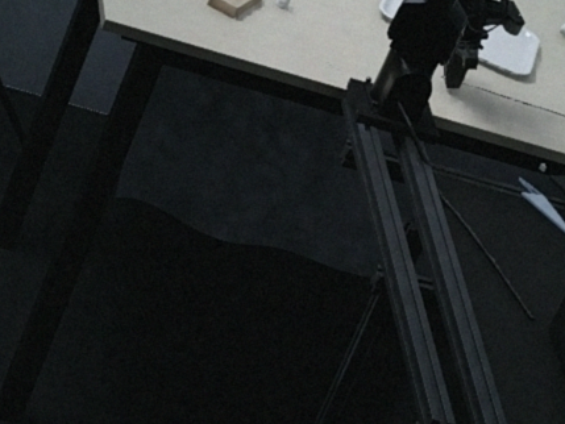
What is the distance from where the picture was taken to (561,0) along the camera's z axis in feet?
14.73

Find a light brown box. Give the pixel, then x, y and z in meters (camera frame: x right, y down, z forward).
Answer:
[233, 3], at (-0.072, -0.309, 3.922)

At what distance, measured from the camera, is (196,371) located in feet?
14.81

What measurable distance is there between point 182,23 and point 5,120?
125.3cm

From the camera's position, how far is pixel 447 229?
140.45 inches

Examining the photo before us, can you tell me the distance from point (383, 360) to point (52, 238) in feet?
2.09

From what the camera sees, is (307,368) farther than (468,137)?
Yes

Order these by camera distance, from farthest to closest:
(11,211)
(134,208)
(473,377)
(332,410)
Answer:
1. (134,208)
2. (11,211)
3. (332,410)
4. (473,377)

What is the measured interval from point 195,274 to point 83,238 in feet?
2.61

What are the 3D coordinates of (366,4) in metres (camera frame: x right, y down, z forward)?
(0.132, -0.326, 4.155)

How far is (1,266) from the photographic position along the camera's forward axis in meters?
4.57

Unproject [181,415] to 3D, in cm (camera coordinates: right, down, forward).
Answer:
(-16.8, 33.6, 437.9)

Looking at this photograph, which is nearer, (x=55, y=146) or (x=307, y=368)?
(x=307, y=368)

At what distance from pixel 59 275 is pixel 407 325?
0.89m

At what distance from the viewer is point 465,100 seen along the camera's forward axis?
3.98 meters

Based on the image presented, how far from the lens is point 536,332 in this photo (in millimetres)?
3470

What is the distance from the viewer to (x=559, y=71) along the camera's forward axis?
13.827 ft

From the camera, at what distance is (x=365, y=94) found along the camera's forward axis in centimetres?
381.3
